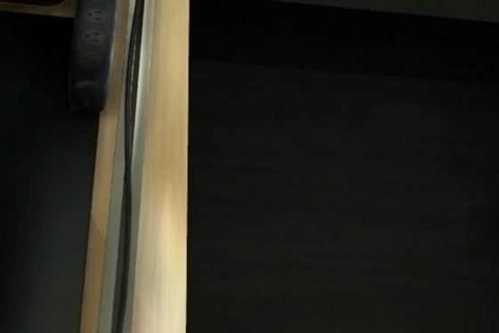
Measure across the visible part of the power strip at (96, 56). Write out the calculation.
True span ≈ 5.4 cm
Opposite edges: (70, 53), (112, 58)
Span in the image = √((112 - 70)² + (58 - 53)²) = 42 px
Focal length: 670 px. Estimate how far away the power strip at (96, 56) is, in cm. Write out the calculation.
Depth = focal length × true span / span in the image = 670 × 5.4 / 42 = 86.1 cm
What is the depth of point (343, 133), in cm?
191.4
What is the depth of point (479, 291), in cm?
171.3
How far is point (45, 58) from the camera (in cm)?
94.6
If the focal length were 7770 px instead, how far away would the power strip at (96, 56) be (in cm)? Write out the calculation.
Depth = focal length × true span / span in the image = 7770 × 5.4 / 42 = 999.0 cm
